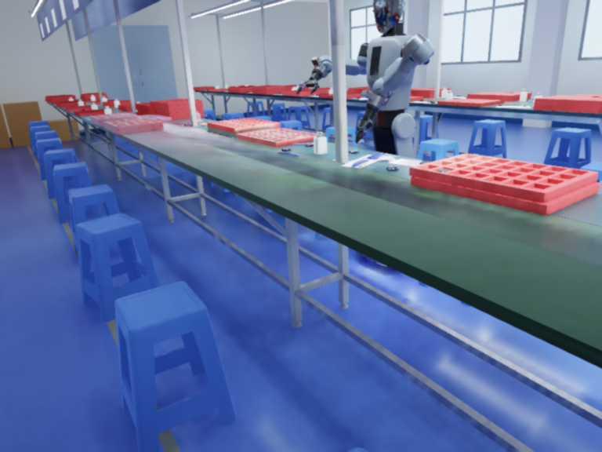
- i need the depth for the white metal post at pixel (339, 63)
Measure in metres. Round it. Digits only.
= 1.9
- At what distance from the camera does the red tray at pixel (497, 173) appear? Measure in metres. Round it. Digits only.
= 1.5
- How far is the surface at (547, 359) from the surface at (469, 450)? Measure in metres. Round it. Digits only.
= 0.7
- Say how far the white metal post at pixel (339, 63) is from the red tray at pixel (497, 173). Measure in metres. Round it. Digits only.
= 0.8
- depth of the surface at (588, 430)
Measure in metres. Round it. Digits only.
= 1.5
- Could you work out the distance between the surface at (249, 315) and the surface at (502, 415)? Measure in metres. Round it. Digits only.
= 1.2
